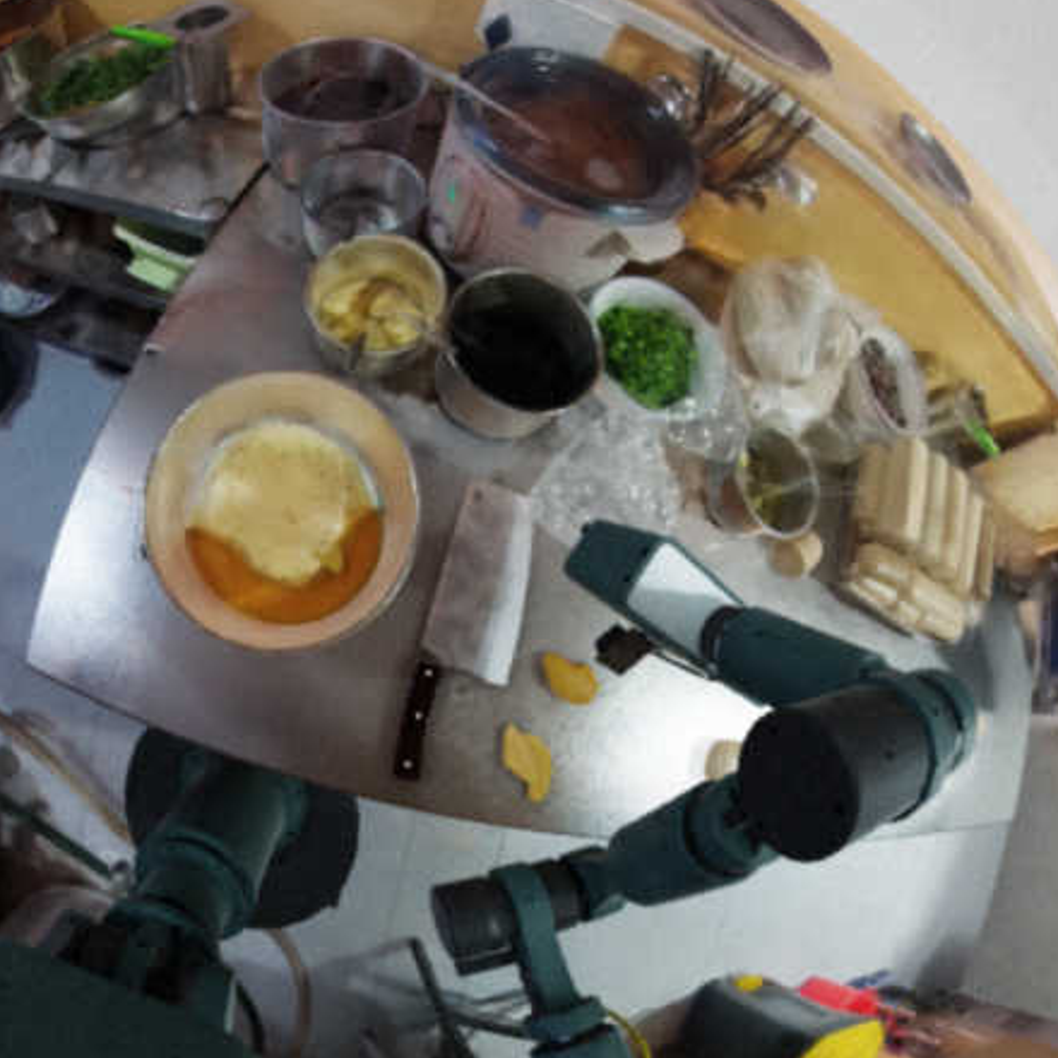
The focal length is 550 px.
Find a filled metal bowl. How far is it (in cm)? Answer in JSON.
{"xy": [253, 467], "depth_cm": 40.4}
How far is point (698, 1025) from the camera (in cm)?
122.7
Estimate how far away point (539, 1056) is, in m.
0.244
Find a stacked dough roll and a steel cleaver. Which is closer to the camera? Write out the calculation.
Stacked dough roll: at (924, 551), depth ≈ 63.8 cm
Steel cleaver: at (486, 583), depth ≈ 52.4 cm
Comparison: 52.4 < 63.8
Answer: steel cleaver
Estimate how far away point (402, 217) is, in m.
0.561
